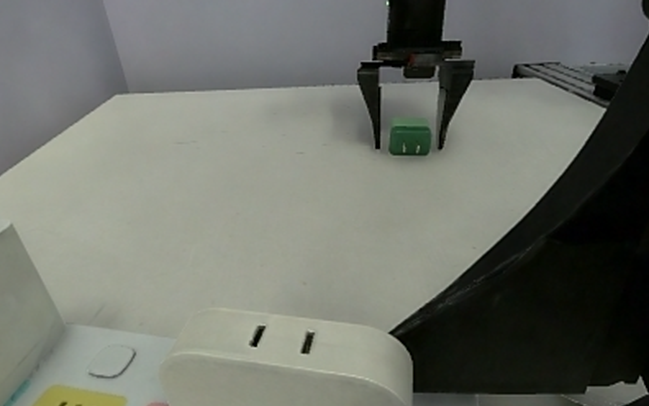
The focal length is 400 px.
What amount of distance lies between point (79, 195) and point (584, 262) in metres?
0.386

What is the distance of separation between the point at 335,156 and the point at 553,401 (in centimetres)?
30.3

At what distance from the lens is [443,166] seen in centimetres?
40.1

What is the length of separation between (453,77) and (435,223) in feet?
0.559

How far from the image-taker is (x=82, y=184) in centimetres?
38.2

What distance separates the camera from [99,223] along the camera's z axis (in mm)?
317

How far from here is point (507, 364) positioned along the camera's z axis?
0.378ft

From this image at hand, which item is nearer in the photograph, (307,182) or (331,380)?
(331,380)

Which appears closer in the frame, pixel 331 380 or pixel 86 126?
pixel 331 380

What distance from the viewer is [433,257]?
0.269m

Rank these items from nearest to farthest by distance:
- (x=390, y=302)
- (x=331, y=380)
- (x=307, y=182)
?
(x=331, y=380) → (x=390, y=302) → (x=307, y=182)

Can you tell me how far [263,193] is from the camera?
0.356m

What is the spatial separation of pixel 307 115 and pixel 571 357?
1.578 ft

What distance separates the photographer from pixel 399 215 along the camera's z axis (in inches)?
12.58

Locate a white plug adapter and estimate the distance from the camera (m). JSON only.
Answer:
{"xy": [340, 396], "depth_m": 0.089}

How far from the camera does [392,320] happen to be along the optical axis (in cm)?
21.9

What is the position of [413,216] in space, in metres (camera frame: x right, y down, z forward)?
(0.070, 0.013, 0.317)

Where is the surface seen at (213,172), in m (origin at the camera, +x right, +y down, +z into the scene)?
(-0.108, -0.026, 0.398)
